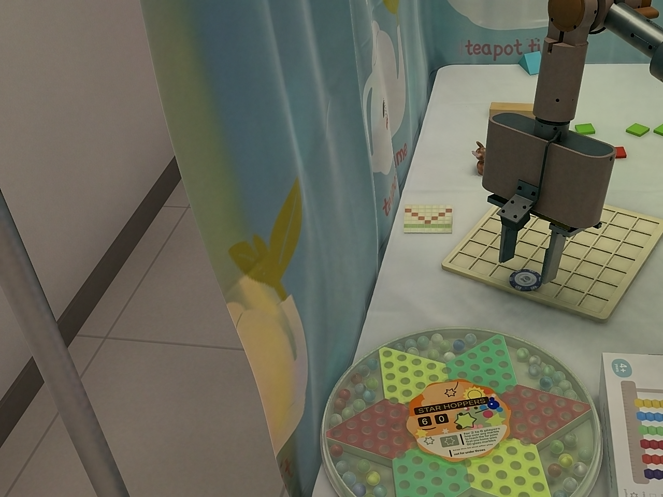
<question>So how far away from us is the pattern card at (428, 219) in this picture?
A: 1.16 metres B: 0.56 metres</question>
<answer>A</answer>
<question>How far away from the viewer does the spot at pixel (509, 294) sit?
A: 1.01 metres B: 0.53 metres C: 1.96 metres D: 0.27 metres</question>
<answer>A</answer>
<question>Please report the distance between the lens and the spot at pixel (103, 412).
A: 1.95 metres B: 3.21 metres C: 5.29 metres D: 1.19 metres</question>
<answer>A</answer>
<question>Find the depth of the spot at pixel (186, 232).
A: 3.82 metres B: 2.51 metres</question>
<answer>B</answer>
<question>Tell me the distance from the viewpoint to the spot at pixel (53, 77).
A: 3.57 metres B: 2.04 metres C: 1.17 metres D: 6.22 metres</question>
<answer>B</answer>
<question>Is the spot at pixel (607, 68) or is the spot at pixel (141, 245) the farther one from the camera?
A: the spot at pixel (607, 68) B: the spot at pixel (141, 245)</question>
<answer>B</answer>
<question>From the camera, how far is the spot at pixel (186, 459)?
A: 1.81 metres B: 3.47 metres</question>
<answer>A</answer>
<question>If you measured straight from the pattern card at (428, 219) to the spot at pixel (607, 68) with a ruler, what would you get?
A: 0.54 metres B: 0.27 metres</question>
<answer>A</answer>
